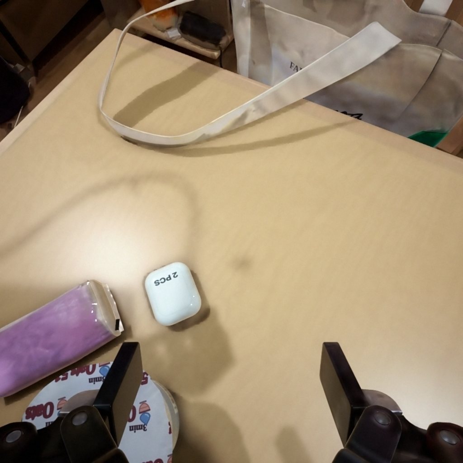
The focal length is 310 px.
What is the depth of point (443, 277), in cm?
29.1
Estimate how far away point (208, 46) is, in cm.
133.1
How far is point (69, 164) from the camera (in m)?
0.369
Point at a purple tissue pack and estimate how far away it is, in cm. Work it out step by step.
Location: (25, 342)
Edges: (36, 309), (67, 366)
Size in the image = √((67 - 36)² + (366 - 309)²) = 65 px
Physical size ≈ 5.9 cm
Distance from the camera = focal length × physical size / size in the image = 310 × 5.9 / 65 = 28.1 cm
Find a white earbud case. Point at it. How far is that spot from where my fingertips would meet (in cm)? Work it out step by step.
Where the fingertips would meet: pixel (231, 341), depth ≈ 16.2 cm
White earbud case: pixel (176, 289), depth ≈ 28.1 cm
Ahead = object depth - fingertip depth = 28.1 - 16.2 = 11.9 cm
Right of the fingertips ≈ -4.9 cm
Down from the fingertips ≈ -0.4 cm
Straight-line distance = √(ahead² + right² + down²) = √(11.9² + (-4.9)² + (-0.4)²) = 12.9 cm
